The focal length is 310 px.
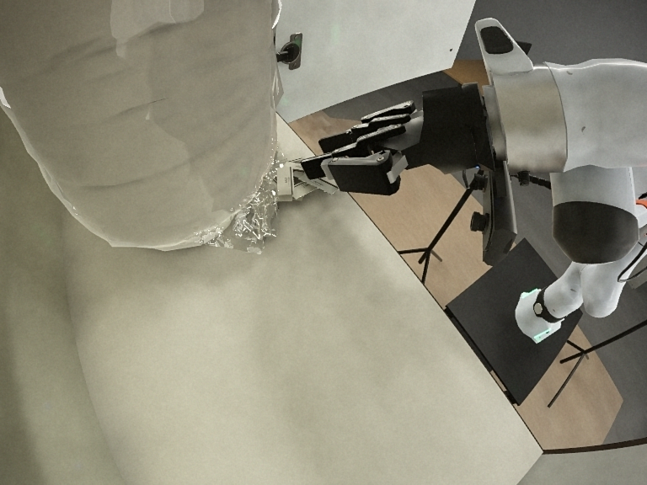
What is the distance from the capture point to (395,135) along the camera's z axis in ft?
0.775

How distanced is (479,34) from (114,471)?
0.445 m

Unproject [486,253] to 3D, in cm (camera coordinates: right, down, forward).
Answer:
(13.5, 0.9, 23.2)

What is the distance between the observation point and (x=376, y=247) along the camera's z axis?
297 mm

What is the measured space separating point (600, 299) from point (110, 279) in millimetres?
925

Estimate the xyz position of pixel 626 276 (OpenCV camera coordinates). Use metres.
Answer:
(0.735, 0.083, 0.492)

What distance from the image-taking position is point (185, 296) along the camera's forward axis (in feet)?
0.818

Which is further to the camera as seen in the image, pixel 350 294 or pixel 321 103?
pixel 321 103

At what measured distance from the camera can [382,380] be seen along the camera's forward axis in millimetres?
229

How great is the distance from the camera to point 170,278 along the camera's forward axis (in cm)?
25.7

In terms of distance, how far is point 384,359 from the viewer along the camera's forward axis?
9.40 inches

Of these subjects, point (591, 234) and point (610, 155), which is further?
point (591, 234)

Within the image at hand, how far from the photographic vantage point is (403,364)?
0.779 ft

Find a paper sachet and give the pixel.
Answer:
(284, 184)

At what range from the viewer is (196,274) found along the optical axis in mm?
262

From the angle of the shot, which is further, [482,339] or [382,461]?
[482,339]

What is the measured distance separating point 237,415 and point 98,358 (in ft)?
0.440

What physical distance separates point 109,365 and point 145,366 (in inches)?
1.45
